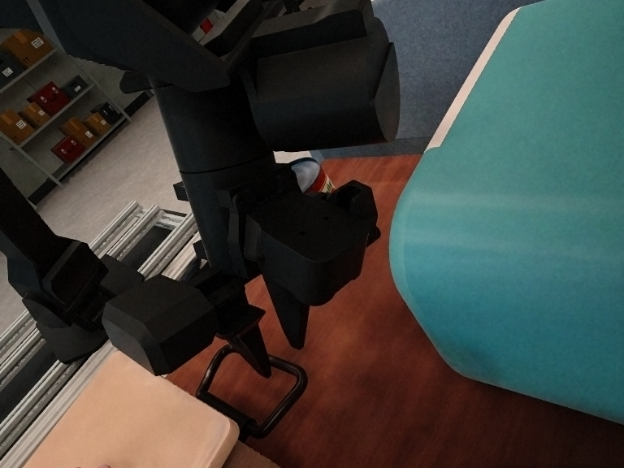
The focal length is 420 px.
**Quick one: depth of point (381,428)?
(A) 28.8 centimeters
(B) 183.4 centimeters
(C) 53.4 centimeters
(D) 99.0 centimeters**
A

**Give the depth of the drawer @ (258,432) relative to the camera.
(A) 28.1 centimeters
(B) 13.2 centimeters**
A

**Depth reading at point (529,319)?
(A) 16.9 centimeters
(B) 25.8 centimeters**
A

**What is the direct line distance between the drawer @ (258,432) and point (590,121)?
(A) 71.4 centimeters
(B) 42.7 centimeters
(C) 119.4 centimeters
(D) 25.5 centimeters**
D

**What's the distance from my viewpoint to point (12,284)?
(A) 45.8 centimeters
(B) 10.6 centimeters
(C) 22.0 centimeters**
A

